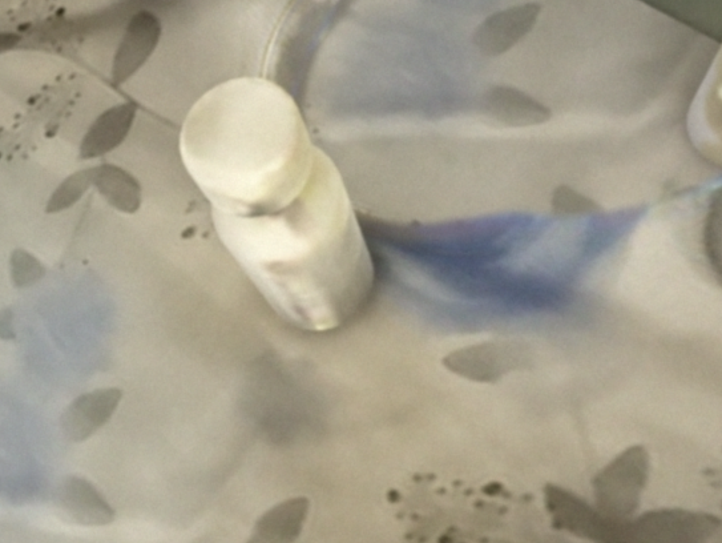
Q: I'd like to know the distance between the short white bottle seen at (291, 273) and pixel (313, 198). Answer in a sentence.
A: It's about 25 mm.
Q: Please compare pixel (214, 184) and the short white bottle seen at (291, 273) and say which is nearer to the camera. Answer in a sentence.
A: Pixel (214, 184) is closest.
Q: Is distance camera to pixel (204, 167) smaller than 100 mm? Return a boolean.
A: false
